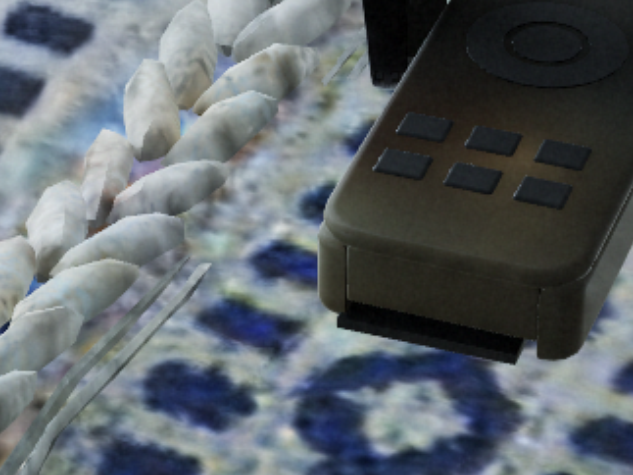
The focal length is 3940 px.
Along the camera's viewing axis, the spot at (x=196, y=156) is 73.8 cm out.
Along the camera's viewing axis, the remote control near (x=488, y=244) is 57.9 cm out.
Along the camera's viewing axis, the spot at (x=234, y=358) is 69.5 cm out.
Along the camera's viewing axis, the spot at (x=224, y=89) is 75.3 cm out.
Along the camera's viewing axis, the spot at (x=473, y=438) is 68.0 cm out.
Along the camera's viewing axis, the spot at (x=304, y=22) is 76.8 cm out.
